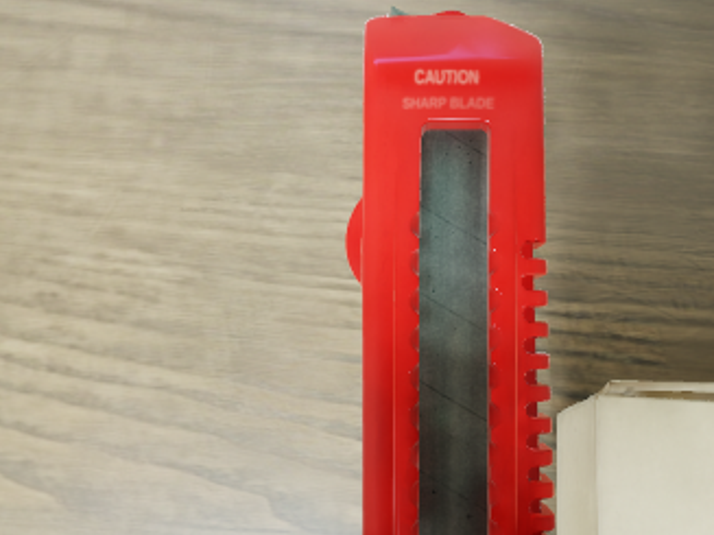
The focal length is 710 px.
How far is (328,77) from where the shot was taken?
291mm

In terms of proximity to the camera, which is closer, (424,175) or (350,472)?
(424,175)

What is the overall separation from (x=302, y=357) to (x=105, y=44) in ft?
0.516

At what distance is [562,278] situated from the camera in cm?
25.7

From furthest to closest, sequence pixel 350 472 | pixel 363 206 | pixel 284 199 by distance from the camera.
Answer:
pixel 284 199, pixel 350 472, pixel 363 206

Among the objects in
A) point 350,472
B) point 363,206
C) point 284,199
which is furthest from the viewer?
point 284,199

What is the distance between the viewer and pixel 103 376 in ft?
0.913

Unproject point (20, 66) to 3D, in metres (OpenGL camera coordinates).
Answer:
(-0.139, 0.083, -0.316)

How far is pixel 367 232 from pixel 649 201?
0.655 feet

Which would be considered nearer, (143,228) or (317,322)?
(317,322)

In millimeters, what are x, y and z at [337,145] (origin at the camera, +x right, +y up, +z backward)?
(-7, 48, -284)

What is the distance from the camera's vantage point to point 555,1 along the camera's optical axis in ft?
0.926

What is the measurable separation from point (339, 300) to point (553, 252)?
0.082 m

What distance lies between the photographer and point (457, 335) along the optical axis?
91 mm

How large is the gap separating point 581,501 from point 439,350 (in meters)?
0.090

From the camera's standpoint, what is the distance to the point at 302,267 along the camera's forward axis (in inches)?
10.82

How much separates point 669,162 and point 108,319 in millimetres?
222

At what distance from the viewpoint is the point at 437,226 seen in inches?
3.65

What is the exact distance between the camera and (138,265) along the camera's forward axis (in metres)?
0.286

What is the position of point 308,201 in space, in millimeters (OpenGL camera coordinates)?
(-18, 25, -280)

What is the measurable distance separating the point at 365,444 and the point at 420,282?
0.022 metres

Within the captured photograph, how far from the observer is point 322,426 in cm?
26.0
